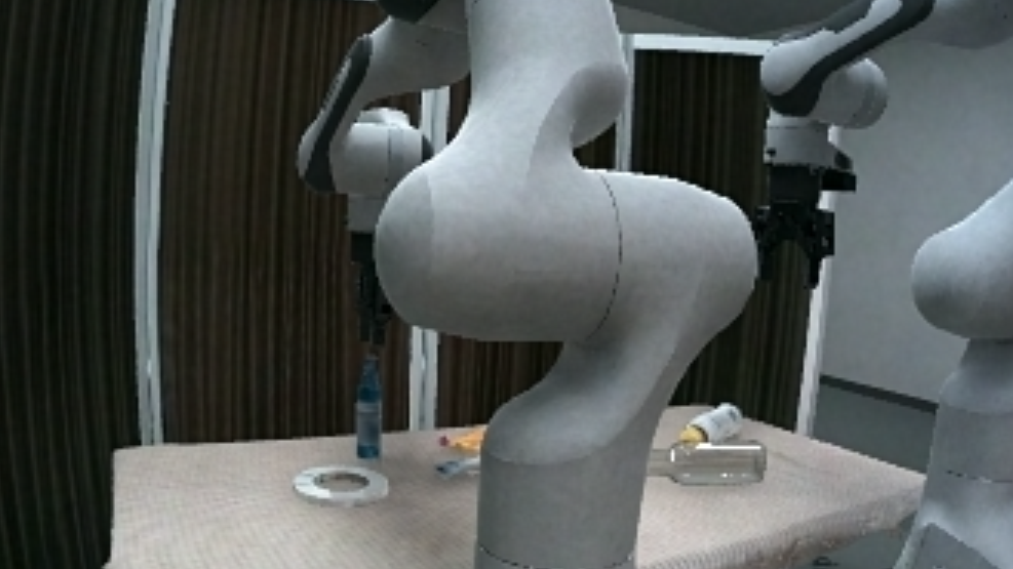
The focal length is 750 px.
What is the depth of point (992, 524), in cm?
61.5
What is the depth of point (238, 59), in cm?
130.2
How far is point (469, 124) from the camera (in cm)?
45.1
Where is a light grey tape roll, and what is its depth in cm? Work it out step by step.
Location: (324, 496)
Edge pixels: (292, 487), (387, 487)
Apparent span = 387 - 292 = 95 px
Real span ≈ 12.6 cm
Distance from the camera = focal length × real span / apparent span = 750 × 12.6 / 95 = 99.5 cm
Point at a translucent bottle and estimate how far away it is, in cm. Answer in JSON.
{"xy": [731, 453], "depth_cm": 106.0}
